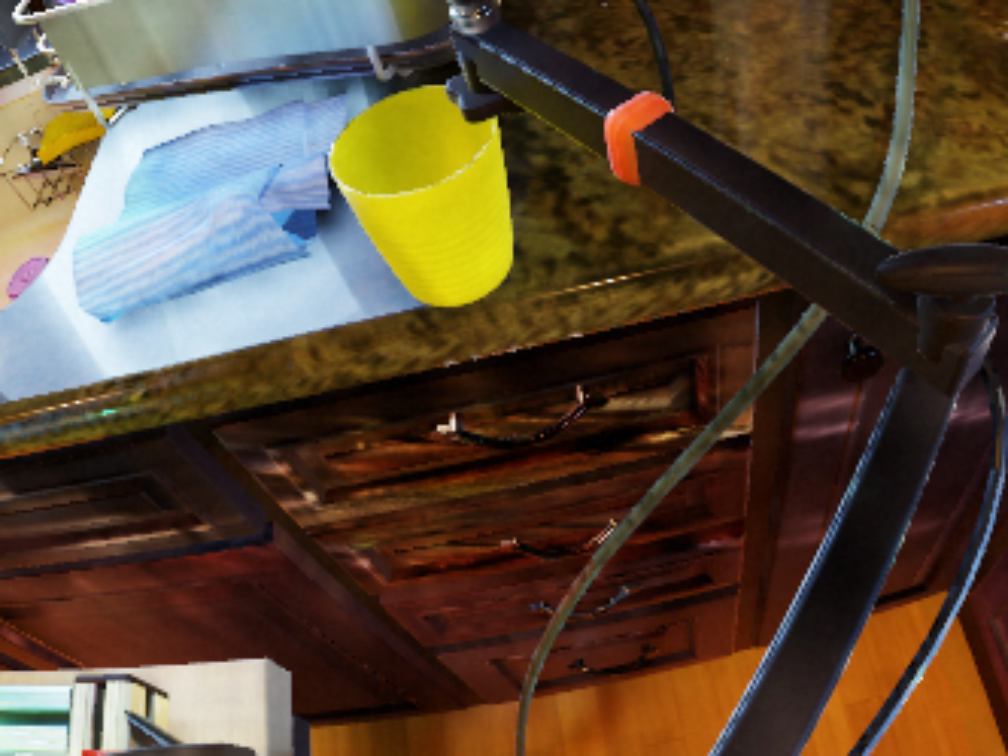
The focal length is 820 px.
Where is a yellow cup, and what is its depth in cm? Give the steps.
Location: (387, 150)
Edge pixels: (385, 98), (497, 285)
Apparent span = √((497 − 385)² + (285 − 98)²) = 218 px
Physical span ≈ 10.3 cm
Distance = focal length × physical span / apparent span = 820 × 10.3 / 218 = 38.7 cm
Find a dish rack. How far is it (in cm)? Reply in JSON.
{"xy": [393, 19], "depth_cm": 45.7}
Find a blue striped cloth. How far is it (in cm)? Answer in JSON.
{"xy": [271, 192], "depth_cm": 40.7}
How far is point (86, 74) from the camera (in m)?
0.52
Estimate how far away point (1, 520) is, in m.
0.49
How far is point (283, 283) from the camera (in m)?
0.42
